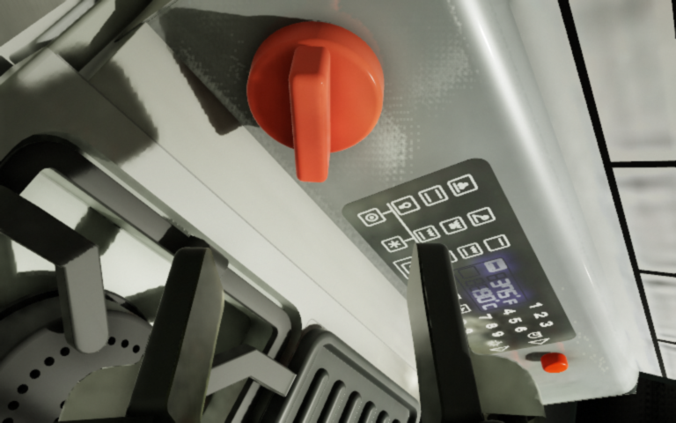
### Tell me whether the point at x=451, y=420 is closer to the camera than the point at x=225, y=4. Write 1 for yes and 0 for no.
1

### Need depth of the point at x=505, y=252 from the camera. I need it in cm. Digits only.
21.2

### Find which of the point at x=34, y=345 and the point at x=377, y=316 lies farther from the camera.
point at x=377, y=316

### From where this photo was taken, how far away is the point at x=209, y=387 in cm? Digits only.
15.5

